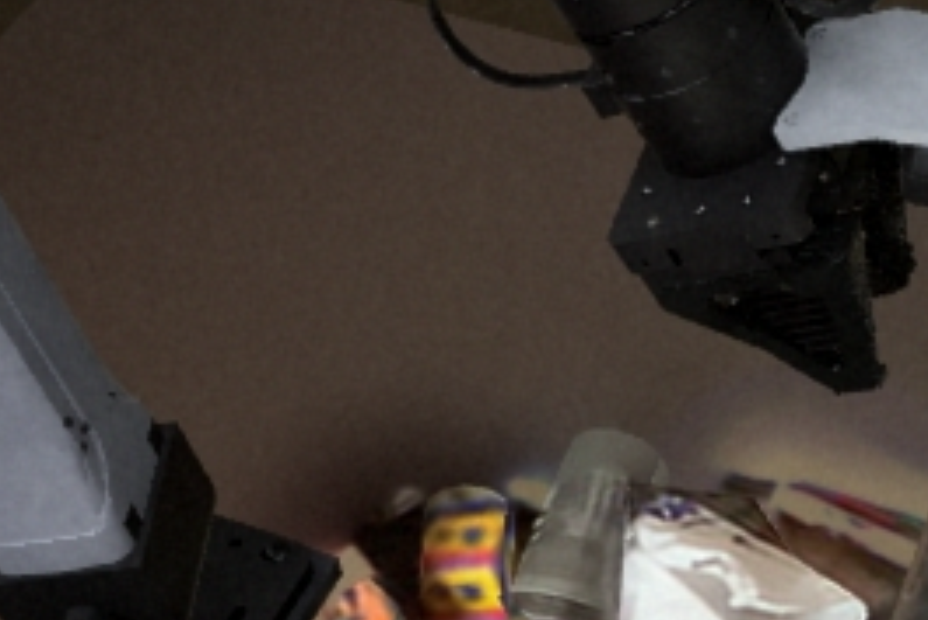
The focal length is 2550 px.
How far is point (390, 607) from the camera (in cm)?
220.9
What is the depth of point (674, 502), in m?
2.28
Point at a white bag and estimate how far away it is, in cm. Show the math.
Position in the image: (719, 579)
Edges: (623, 582), (868, 613)
Size in the image = √((868 − 623)² + (613 − 582)²) = 247 px
Actual size ≈ 21.9 cm
Distance = focal length × actual size / size in the image = 2550 × 21.9 / 247 = 226.1 cm
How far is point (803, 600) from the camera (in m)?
2.25
